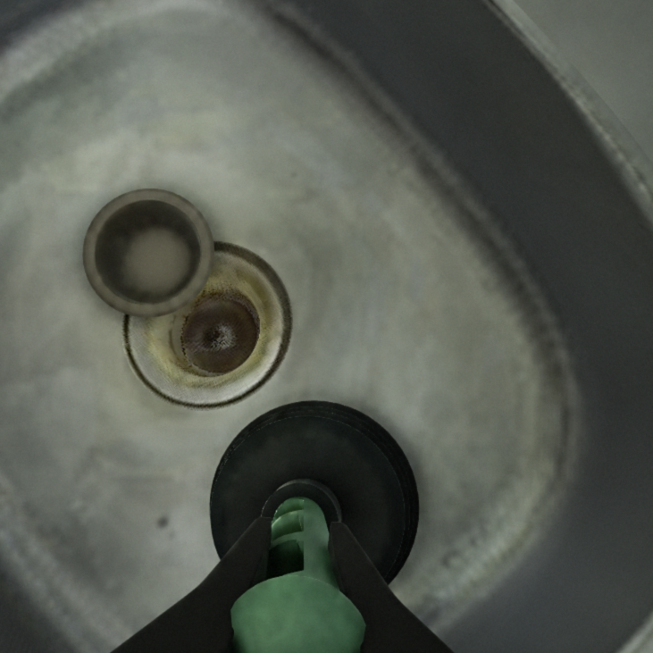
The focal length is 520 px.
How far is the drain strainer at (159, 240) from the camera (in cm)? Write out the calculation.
Real span ~ 6.9 cm
Opposite edges: (101, 299), (195, 206)
Span in the image = sqrt((195 - 101)**2 + (299 - 206)**2) = 132 px
Distance from the camera = focal length * real span / span in the image = 520 * 6.9 / 132 = 27.2 cm
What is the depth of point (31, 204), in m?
0.296
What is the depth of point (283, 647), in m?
0.061
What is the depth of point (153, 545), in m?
0.265
